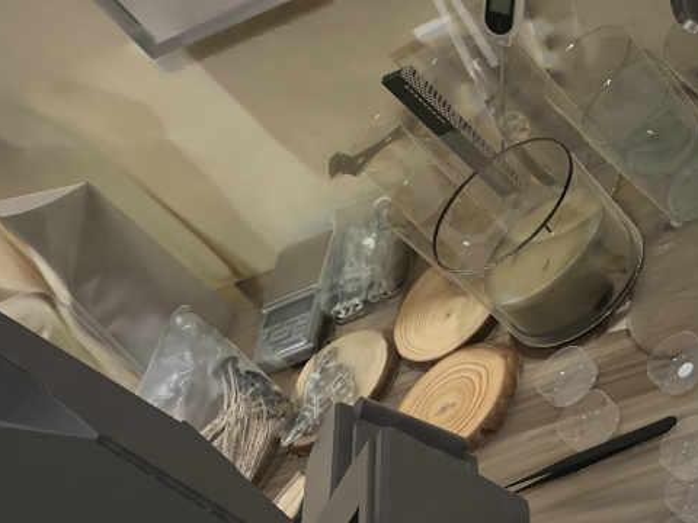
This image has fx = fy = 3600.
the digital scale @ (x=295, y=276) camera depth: 8.0 feet
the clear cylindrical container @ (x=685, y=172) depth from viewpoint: 7.2 feet
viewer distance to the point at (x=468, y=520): 5.3 feet
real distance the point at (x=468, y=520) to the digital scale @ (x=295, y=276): 2.8 feet
